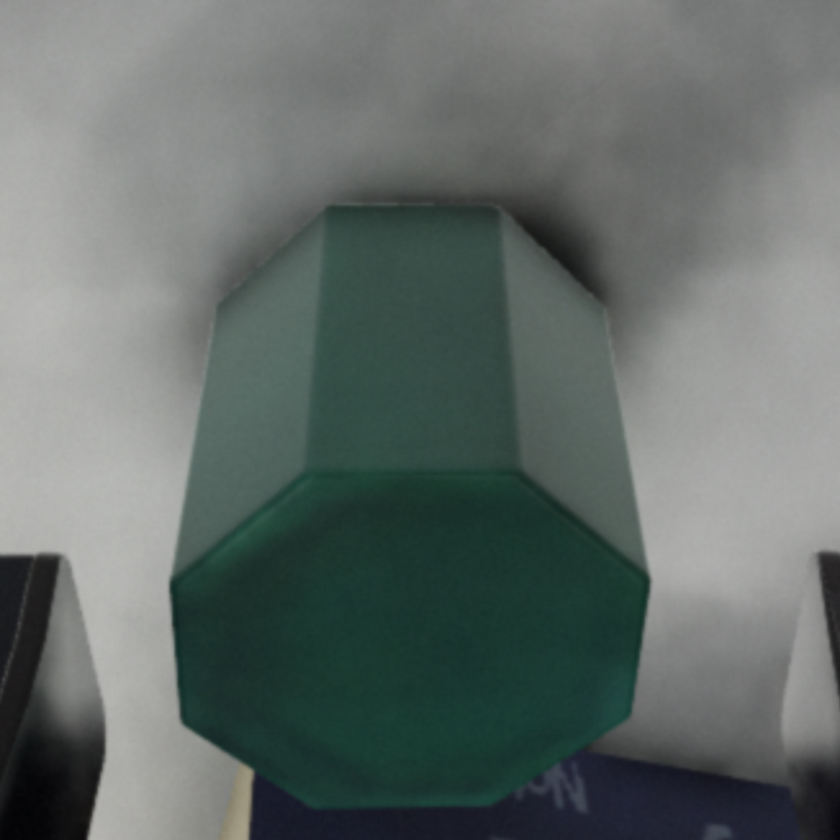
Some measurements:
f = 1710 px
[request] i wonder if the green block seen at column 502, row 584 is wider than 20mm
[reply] yes
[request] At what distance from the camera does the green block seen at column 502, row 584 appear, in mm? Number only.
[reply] 132
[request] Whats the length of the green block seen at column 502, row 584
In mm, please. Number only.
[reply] 53
